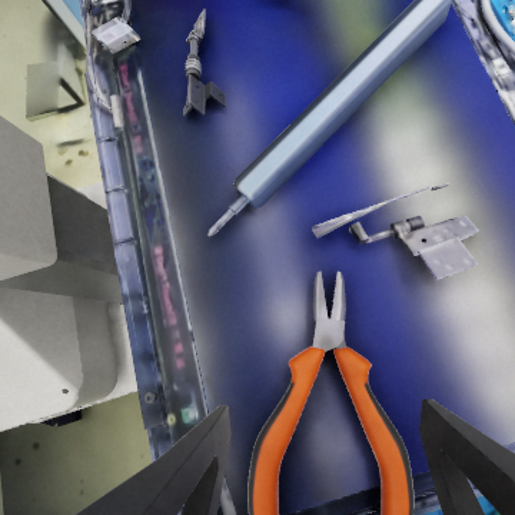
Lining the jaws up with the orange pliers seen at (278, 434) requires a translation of 1.8 cm to the left and 3.2 cm down.
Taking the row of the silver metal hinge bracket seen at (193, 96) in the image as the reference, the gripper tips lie below it.
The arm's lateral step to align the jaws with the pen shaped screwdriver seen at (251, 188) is 3.5 cm to the left.
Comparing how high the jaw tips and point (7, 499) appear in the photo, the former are higher.
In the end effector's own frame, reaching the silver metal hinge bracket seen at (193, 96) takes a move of 7.0 cm to the left, 12.0 cm up and 10.7 cm forward.
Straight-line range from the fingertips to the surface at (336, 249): 8.8 cm.
